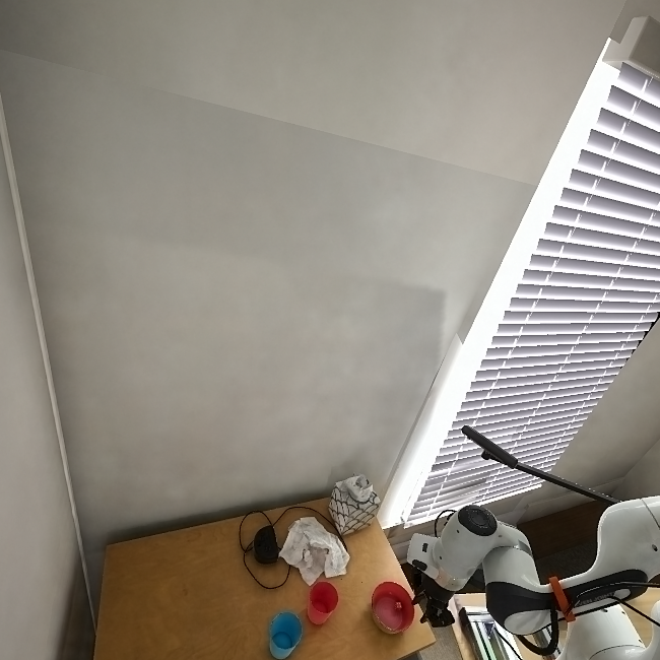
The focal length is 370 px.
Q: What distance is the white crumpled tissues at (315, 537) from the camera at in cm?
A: Looks like 108.2 centimeters.
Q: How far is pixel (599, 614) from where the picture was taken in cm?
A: That's 71.8 centimeters.
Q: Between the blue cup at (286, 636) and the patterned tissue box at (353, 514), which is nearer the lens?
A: It's the blue cup.
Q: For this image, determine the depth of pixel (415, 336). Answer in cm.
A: The camera is 106.3 centimeters from pixel (415, 336).
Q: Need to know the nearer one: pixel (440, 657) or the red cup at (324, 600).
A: The red cup at (324, 600), it seems.
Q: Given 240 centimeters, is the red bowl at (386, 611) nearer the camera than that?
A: yes
